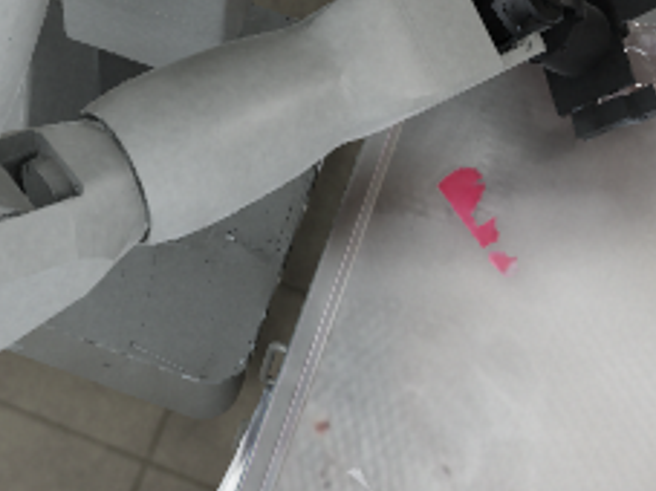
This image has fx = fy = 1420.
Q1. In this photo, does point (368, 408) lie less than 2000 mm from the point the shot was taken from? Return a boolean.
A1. true

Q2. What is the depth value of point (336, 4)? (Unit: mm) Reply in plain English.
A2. Its depth is about 922 mm.

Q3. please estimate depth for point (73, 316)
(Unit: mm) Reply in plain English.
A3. Depth: 1669 mm.

